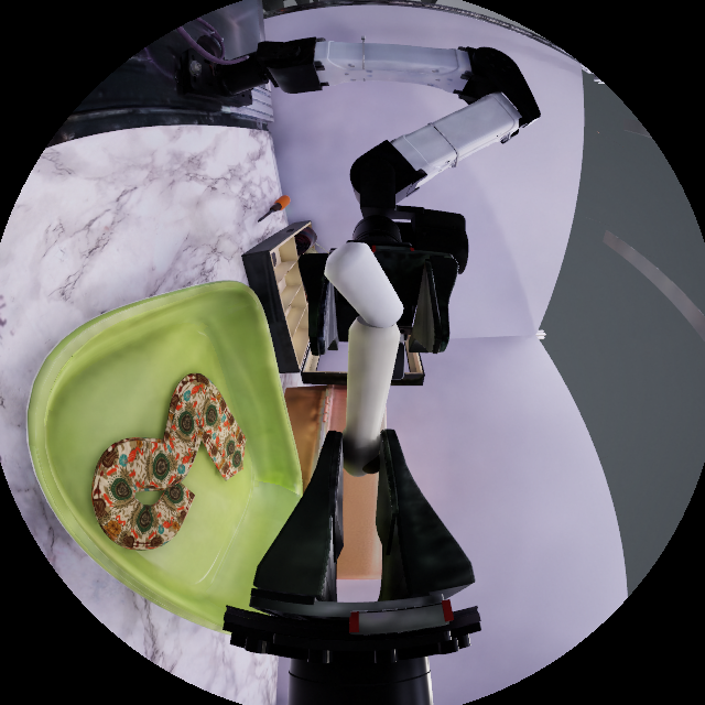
camera-nearest of the spot at pixel [236, 359] and the patterned curvy slab at [192, 394]:
the patterned curvy slab at [192, 394]
more distant of the spot at pixel [513, 503] / the spot at pixel [390, 202]:
the spot at pixel [513, 503]
estimated depth of the spot at pixel [312, 407]:
50 centimeters
camera range to the spot at pixel [367, 163]:
20 centimeters
the spot at pixel [489, 587] distance from viewpoint:
33 centimeters
range to the spot at pixel [269, 252]:
36 centimeters
